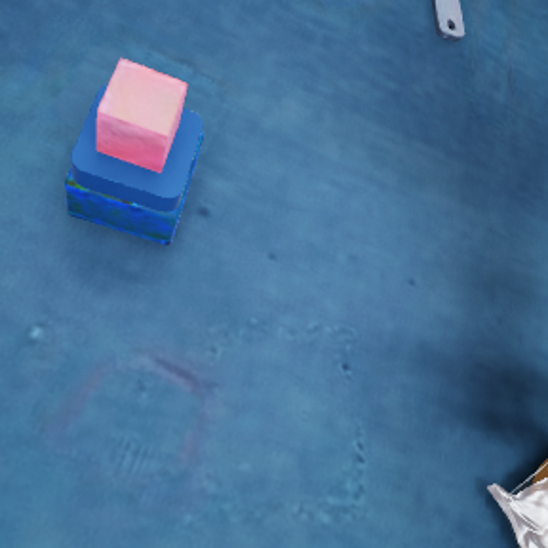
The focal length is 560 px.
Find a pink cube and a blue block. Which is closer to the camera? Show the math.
Pink cube: pixel (143, 117), depth: about 27.3 cm
Blue block: pixel (143, 206), depth: about 31.3 cm
Depths: 27.3 < 31.3
Closer: pink cube
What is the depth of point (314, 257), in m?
0.38
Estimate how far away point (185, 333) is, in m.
0.33
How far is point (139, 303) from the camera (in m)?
0.33
